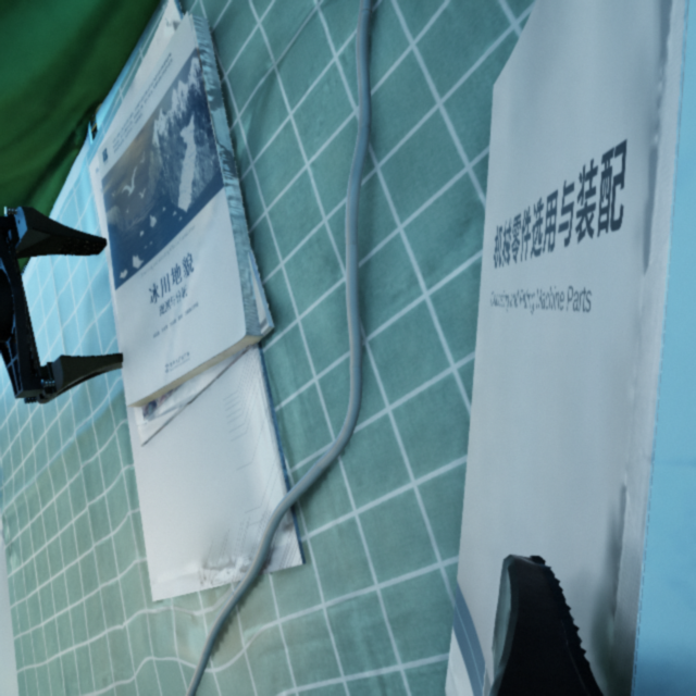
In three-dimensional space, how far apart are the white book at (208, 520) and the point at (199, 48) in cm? 32.7 centimetres.
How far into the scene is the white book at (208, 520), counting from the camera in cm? 46.9 centimetres.
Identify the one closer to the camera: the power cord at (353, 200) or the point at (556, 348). The point at (556, 348).
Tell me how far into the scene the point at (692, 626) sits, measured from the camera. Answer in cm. 9.7 centimetres.
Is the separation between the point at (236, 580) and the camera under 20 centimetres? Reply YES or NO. NO.
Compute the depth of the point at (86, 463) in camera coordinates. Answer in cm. 65.8 centimetres.
